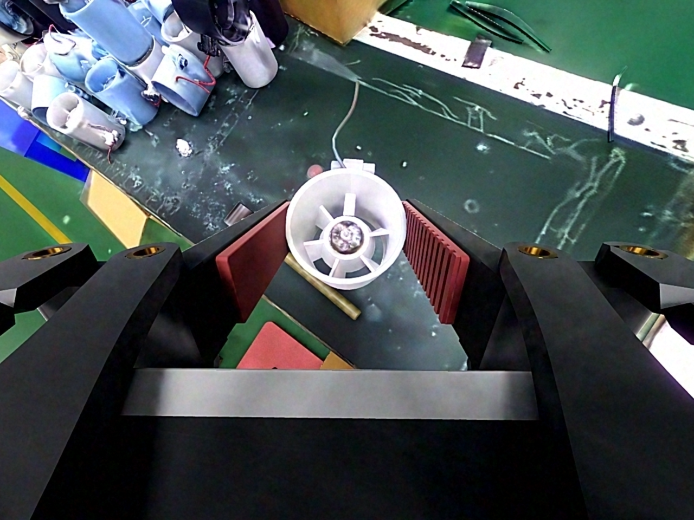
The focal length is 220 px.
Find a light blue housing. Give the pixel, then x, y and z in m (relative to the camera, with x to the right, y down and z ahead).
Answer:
(108, 20), at (-0.271, -0.272, 0.255)

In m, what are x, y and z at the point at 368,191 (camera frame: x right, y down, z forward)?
(0.012, -0.037, 0.120)

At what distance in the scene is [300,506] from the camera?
1.5 cm

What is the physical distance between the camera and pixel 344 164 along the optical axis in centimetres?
12.4

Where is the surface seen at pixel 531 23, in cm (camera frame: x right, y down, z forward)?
(23.6, -30.3, 28.8)

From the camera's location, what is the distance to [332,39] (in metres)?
0.314

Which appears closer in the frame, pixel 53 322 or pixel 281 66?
pixel 53 322

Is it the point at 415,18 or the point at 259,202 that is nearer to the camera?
the point at 259,202

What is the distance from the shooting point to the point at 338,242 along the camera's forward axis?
123 mm

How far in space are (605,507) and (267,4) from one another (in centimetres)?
45.3

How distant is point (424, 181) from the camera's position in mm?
260

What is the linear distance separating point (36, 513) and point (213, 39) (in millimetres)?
398

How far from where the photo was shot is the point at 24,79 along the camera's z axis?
0.340 metres

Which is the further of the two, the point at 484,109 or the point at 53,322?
the point at 484,109

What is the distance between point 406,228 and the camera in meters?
0.104

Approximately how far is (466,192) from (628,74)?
0.235 meters

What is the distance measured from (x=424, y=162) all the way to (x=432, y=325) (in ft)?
0.607

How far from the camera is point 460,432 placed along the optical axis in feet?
0.064

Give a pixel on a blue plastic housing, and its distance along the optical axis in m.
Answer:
(126, 92), 0.310 m

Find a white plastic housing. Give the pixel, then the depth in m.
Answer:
[324, 197], 0.126 m
